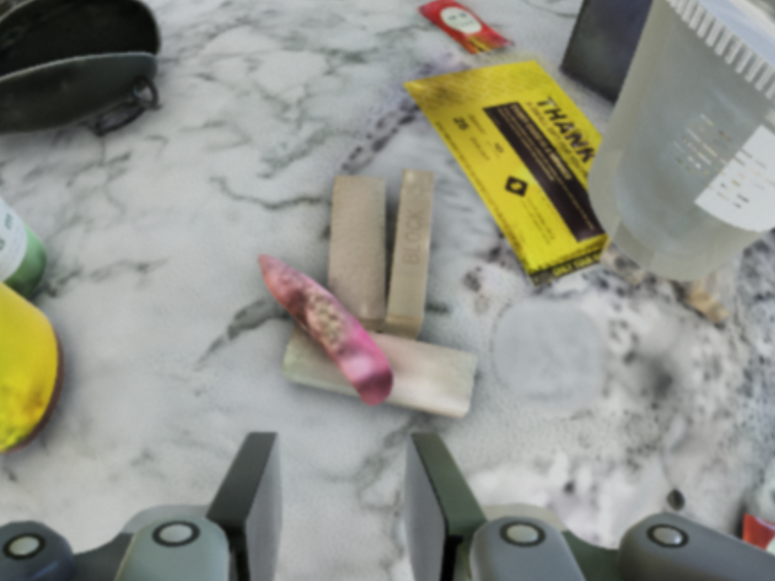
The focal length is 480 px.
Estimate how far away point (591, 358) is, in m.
0.201
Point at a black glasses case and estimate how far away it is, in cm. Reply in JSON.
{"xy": [22, 59], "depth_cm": 27.8}
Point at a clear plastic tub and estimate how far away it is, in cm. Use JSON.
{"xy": [717, 75], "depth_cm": 10.1}
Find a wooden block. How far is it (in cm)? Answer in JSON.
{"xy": [401, 323], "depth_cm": 19.2}
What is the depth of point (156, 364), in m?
0.210
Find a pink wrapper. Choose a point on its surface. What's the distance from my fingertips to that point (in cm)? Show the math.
Where the fingertips would meet: at (344, 477), depth ≈ 9.8 cm
Pink wrapper: at (360, 358), depth ≈ 18.8 cm
Forward = object depth − fingertip depth = 18.8 − 9.8 = 9.0 cm
Right of the fingertips ≈ 0.8 cm
Down from the fingertips ≈ -2.3 cm
Total distance = √(forward² + right² + down²) = √(9.0² + 0.8² + (-2.3)²) = 9.3 cm
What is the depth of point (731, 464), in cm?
17.8
